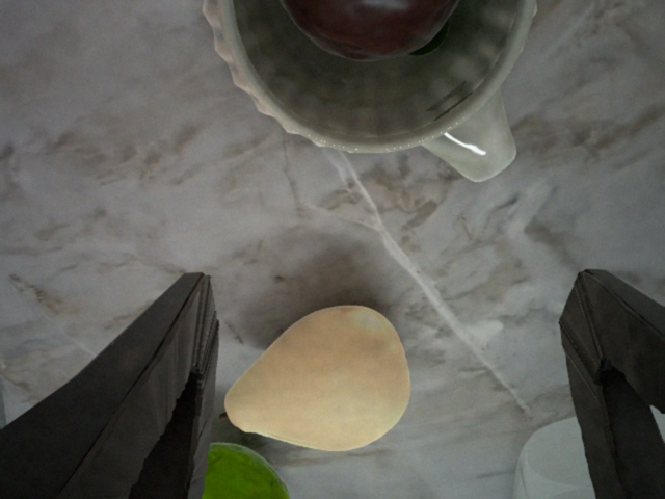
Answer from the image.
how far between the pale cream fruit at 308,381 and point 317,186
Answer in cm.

Roughly 8.6cm in a straight line.

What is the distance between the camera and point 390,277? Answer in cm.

27.4cm.

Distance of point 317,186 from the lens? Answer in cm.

I'd say 24.9cm.

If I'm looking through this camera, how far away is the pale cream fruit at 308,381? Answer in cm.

It's about 23.8cm away.

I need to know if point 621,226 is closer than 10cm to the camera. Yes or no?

No.

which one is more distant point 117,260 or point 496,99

That's point 117,260.

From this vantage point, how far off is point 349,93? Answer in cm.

Approximately 21.8cm.

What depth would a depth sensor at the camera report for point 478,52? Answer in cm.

Its depth is about 20.0cm.

